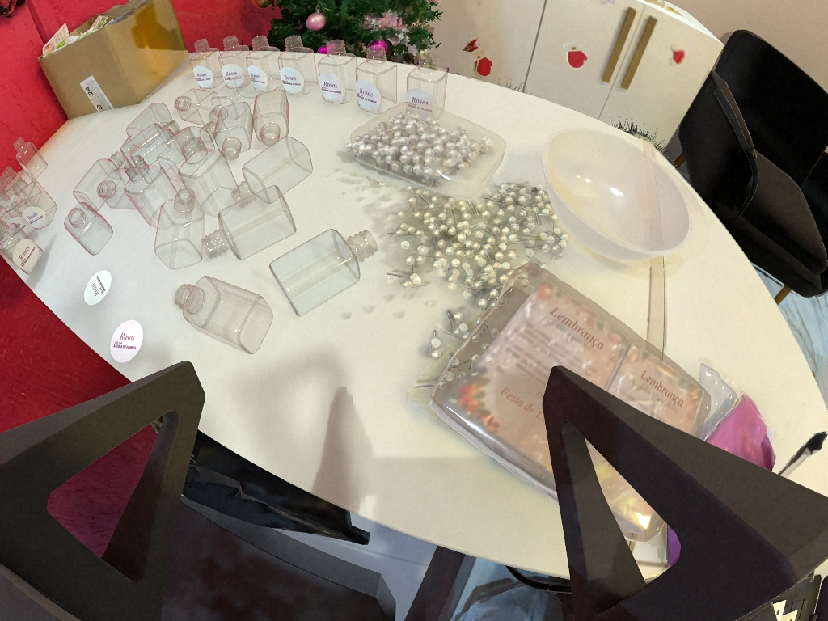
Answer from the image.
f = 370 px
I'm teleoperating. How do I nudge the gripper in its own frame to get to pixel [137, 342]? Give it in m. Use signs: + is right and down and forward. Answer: [-0.162, 0.048, 0.080]
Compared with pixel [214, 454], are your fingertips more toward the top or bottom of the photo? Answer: top
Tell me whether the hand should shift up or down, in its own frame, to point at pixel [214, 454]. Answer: down
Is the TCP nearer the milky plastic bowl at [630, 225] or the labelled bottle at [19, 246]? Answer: milky plastic bowl
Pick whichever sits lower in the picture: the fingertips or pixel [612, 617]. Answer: pixel [612, 617]
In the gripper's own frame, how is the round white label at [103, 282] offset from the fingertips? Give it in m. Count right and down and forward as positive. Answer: [-0.219, 0.022, 0.117]
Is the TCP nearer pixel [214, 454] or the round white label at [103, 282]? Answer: round white label at [103, 282]
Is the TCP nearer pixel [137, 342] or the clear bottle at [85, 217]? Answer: pixel [137, 342]
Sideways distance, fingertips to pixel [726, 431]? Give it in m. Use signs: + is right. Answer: 0.207
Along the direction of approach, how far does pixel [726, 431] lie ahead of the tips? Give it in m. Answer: 0.030
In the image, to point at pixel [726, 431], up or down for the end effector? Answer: down
